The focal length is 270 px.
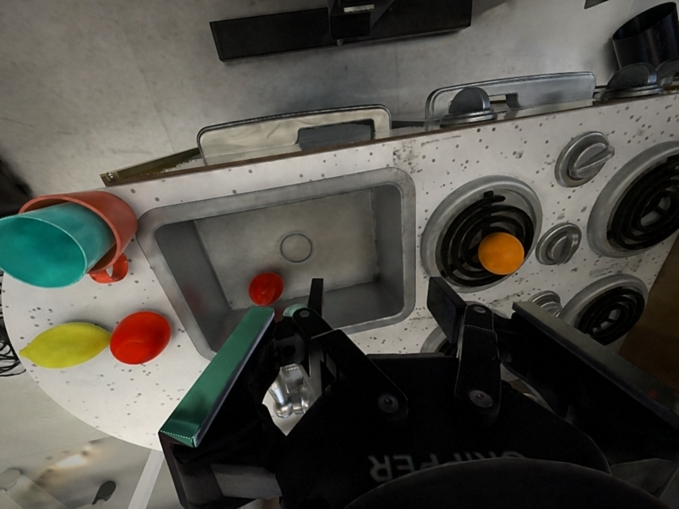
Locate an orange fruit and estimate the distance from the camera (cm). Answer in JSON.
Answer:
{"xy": [503, 250], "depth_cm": 24.7}

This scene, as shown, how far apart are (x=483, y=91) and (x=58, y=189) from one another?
0.959m

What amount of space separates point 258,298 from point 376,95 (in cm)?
65.2

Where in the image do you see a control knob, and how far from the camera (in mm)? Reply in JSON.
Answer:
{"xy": [474, 103], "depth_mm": 271}

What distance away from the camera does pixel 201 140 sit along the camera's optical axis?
32.1cm

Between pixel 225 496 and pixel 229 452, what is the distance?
15 mm

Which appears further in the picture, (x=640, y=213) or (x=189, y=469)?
(x=640, y=213)

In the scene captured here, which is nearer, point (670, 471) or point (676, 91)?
point (670, 471)

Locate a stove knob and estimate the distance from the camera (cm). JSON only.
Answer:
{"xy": [583, 166], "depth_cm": 25.6}

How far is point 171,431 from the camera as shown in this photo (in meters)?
0.064

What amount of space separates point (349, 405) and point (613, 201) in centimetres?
37.2

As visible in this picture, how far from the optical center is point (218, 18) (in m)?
0.594

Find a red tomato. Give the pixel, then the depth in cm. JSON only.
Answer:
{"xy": [143, 328], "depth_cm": 24.3}

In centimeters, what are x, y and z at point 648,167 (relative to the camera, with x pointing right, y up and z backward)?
(31.7, 8.9, -27.5)

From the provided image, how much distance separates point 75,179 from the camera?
68.4 centimetres

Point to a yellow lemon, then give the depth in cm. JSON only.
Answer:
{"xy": [48, 348], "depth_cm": 22.7}

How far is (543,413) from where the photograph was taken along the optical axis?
74mm

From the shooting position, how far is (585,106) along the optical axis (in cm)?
26.1

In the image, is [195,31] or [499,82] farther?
[195,31]

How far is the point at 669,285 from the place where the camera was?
1.190ft

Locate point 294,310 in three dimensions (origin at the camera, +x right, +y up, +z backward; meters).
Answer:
(-0.022, -0.027, -0.131)

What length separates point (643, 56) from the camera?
70.3cm
